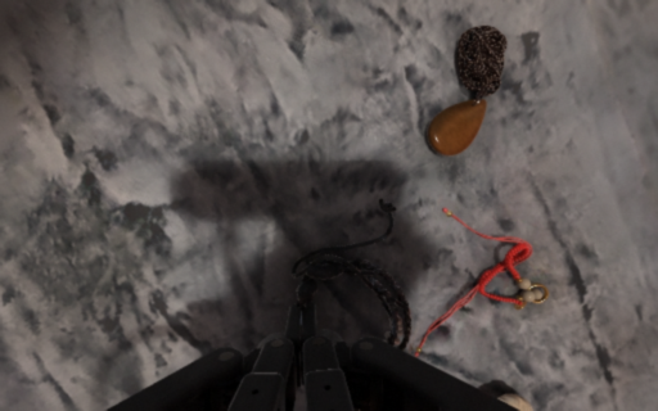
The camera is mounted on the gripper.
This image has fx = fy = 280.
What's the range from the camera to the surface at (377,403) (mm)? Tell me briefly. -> Approximately 101 mm.
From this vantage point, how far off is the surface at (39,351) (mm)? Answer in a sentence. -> It's about 162 mm away.
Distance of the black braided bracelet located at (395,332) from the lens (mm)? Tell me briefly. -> 139 mm from the camera.
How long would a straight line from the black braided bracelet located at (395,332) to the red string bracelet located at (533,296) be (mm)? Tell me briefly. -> About 95 mm.
